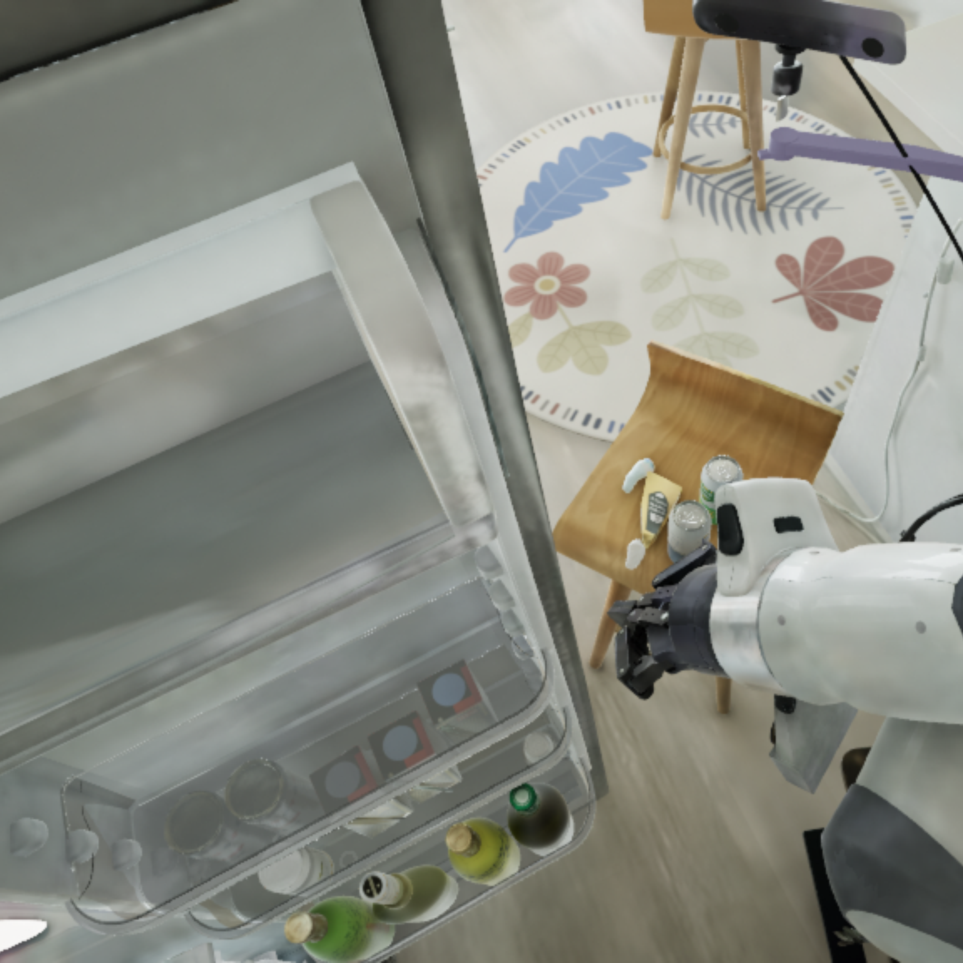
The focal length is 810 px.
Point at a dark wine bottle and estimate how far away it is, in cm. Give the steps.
Pixel: (539, 818)
Endpoints: (510, 831), (566, 803)
Size in the image = √((566 − 510)² + (831 − 803)²) = 63 px
Actual size ≈ 7.3 cm
Distance = focal length × actual size ÷ size in the image = 810 × 7.3 ÷ 63 = 93.9 cm
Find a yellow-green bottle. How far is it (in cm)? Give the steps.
Pixel: (497, 860)
Endpoints: (453, 867), (508, 835)
Size in the image = √((508 − 453)² + (867 − 835)²) = 64 px
Actual size ≈ 7.6 cm
Distance = focal length × actual size ÷ size in the image = 810 × 7.6 ÷ 64 = 96.2 cm
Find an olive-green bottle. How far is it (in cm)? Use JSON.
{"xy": [428, 893], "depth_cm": 92.8}
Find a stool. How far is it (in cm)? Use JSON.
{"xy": [684, 32], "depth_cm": 204.5}
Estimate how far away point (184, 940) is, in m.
1.09
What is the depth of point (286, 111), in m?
0.27
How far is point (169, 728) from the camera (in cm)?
65.8
